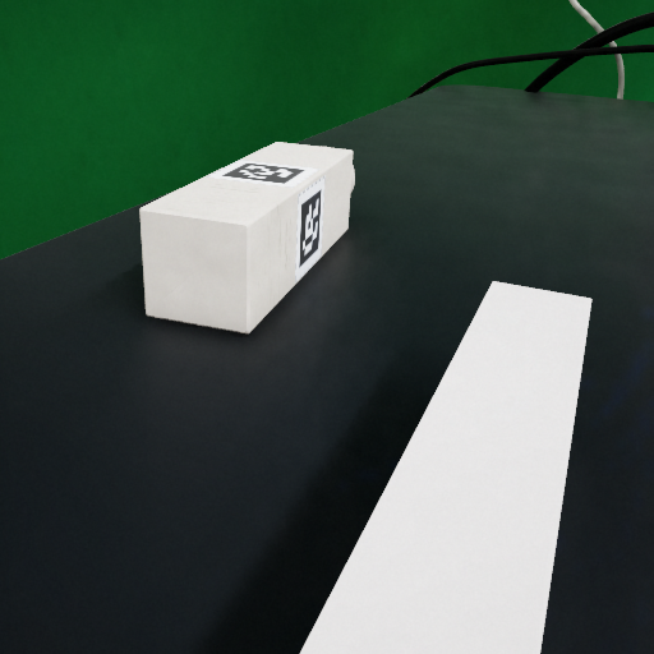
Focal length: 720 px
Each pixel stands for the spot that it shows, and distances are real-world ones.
As the crow flies, pixel (383, 565) to pixel (289, 201) is 0.14 metres.
The distance from the camera to pixel (383, 565) comes out to 0.07 metres.
Weighing pixel (289, 201) against pixel (486, 229) for camera distance, the nearer is pixel (289, 201).
In this image, the depth of pixel (627, 457) is roughly 0.15 metres.
In terms of distance to the camera, between pixel (422, 157) and pixel (593, 229) the larger belongs to pixel (422, 157).
Pixel (500, 555) lies at roughly 0.08 metres from the camera.
